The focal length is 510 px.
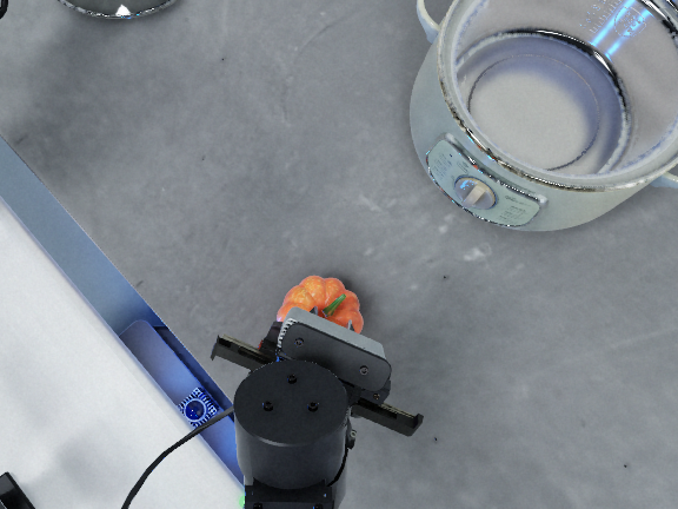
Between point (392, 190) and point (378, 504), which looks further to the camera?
point (392, 190)

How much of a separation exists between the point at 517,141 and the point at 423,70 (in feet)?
0.397

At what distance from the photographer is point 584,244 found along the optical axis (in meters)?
0.563

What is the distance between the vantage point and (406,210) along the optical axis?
22.10 inches

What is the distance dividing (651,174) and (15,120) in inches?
25.50

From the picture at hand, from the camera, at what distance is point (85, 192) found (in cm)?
54.7

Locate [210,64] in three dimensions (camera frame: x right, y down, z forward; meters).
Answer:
(-0.153, -0.225, 0.590)

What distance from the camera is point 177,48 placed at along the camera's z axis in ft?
1.943

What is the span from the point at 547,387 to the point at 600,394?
5.2cm

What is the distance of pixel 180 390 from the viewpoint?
1.080 meters

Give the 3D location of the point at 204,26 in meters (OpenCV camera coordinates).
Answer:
(-0.163, -0.275, 0.601)

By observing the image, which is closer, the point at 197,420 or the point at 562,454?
the point at 562,454

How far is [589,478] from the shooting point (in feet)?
1.672

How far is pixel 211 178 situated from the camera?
1.832 feet

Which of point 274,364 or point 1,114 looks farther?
point 1,114

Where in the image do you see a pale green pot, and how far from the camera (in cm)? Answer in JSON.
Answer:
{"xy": [504, 130], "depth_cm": 53.3}

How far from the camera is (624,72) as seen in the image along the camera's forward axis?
1.781 ft

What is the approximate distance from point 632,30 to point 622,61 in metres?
0.035
